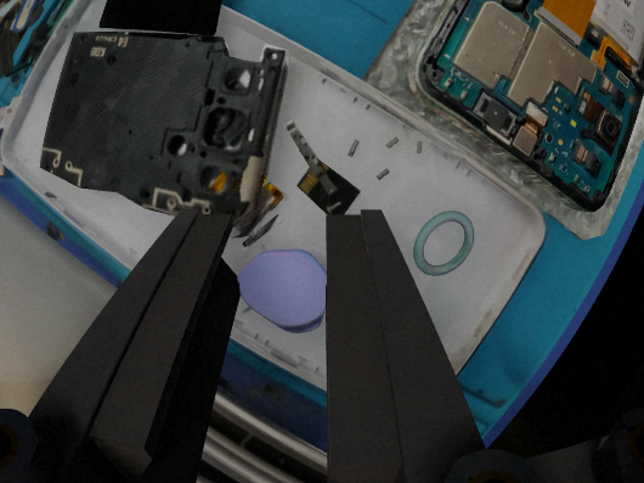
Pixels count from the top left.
Does the opened phone at pixel (486, 65) sit on the left-hand side of the gripper in this picture?
No

How far above or below the gripper's pointing line does the small black electronic component at pixel (337, 197) sit in the in-hand camera in inches? Use a full sentence.
In the gripper's frame, the small black electronic component at pixel (337, 197) sits relative to its pointing line, up or down, at 0.2 inches up.

In a straight line, how far is the black phone midframe plate at pixel (108, 107) from the fingertips in inches? Use a full sentence.
From the end effector fingertips to the black phone midframe plate at pixel (108, 107) it is 2.5 inches.

Determine if the end effector, advanced 1.6 inches along its pointing direction, would still be short of the opened phone at pixel (486, 65).
No

How far is the opened phone at pixel (486, 65) displaced vertically from the end effector's aim, in the end effector frame in inches? Use a full sentence.
In the wrist view, the vertical jog that puts the tool tip in line with the opened phone at pixel (486, 65) is 1.6 inches up.

Compute the distance along the gripper's forward axis from the finger tips to the small black electronic component at pixel (337, 197). I need it in inches. Use a full sentence.
To be level with the small black electronic component at pixel (337, 197), the gripper must still advance 0.8 inches.

